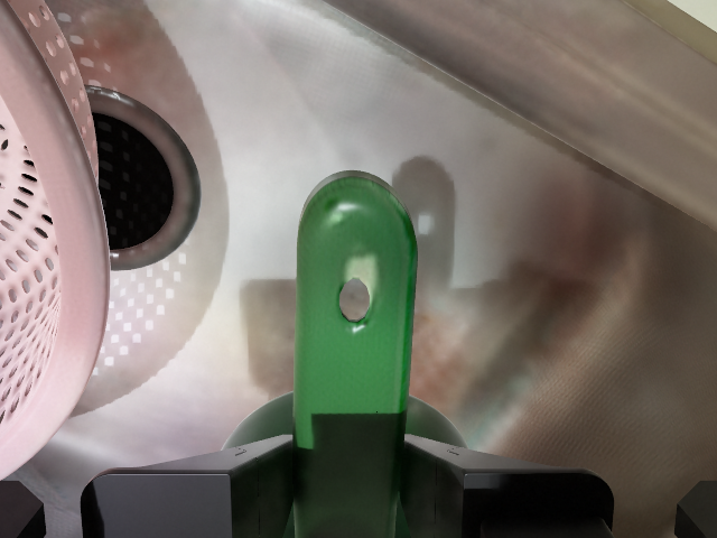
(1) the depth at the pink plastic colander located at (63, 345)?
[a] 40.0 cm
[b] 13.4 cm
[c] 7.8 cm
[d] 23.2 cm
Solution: d
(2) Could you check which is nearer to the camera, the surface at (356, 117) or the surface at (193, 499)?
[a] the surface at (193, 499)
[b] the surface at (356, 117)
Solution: a
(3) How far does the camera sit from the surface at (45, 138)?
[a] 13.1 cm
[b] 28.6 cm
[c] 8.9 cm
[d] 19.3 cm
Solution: d
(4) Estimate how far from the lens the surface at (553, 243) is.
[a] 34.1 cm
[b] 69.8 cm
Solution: a
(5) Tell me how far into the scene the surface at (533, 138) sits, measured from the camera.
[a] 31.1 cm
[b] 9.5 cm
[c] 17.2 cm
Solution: a
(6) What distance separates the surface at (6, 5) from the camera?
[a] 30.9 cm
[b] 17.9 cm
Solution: b
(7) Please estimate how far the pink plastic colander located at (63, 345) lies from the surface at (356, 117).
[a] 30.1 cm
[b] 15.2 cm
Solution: b
